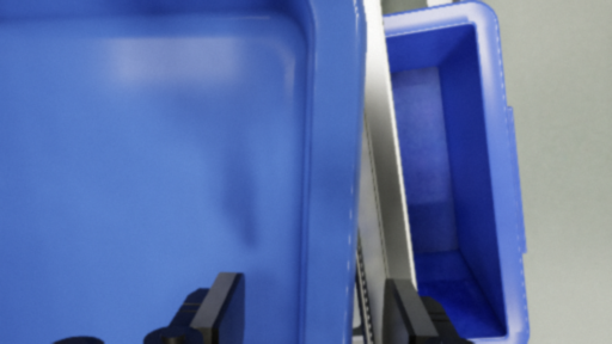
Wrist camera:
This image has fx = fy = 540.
Is pixel 255,117 set back farther from the camera than pixel 512,215?
Answer: no
I'm trying to tell which is farther from the camera, pixel 354,102 or pixel 18,179.
Answer: pixel 18,179
So how far away from us is pixel 543,145 in this picture? (Unit: m)
Answer: 0.842 meters
What is the true 3D distance from pixel 543,145 to pixel 60,35? (Unit: m)
Answer: 0.796 meters
i need the depth for pixel 60,35
(Unit: m)
Answer: 0.195 meters
